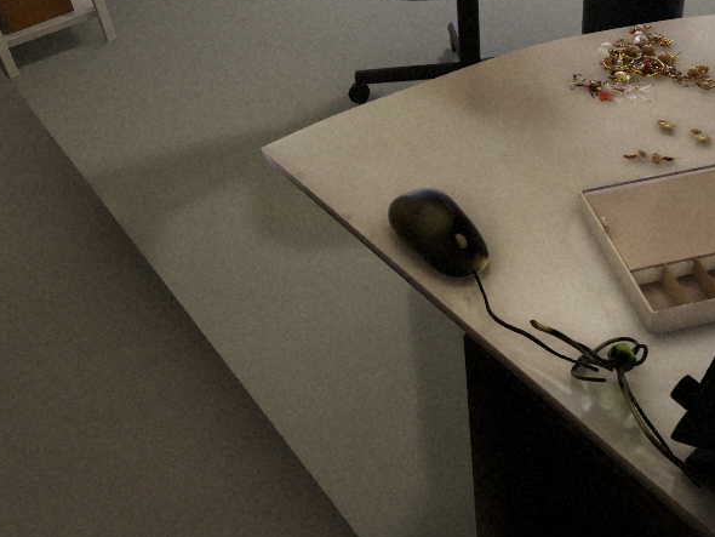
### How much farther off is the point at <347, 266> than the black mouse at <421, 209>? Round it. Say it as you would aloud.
one hundred twelve centimetres

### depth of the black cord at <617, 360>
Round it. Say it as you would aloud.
fifty-eight centimetres

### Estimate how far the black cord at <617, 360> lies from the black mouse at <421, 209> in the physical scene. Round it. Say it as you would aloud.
twenty-one centimetres

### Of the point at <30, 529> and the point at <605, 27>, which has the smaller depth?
the point at <605, 27>

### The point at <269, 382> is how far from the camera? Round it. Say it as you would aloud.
one hundred sixty-one centimetres

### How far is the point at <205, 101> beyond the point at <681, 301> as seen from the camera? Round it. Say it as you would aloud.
one hundred seventy-eight centimetres

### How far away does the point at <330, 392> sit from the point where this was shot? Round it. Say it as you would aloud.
one hundred fifty-eight centimetres

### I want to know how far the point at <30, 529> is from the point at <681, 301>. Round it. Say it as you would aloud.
one hundred twenty-one centimetres

